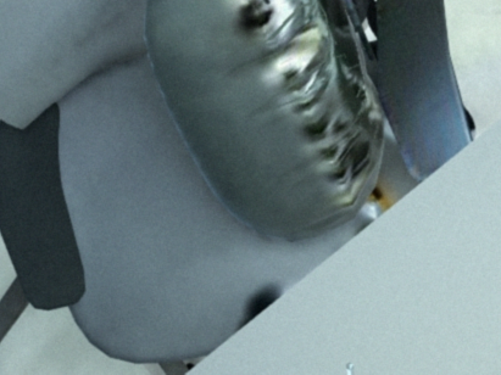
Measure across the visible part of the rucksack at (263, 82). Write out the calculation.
Actual span ~ 27.3 cm
Edge pixels: (173, 119), (367, 40)
Span in pixels = sqrt((367 - 173)**2 + (119 - 40)**2) = 209 px
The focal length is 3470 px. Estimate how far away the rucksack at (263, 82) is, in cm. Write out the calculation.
Depth = focal length * actual span / span in pixels = 3470 * 27.3 / 209 = 453.3 cm
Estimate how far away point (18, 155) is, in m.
4.55
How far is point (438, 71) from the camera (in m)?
4.40
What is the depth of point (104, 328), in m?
4.50
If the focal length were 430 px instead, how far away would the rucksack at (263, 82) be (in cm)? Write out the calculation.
Depth = focal length * actual span / span in pixels = 430 * 27.3 / 209 = 56.2 cm
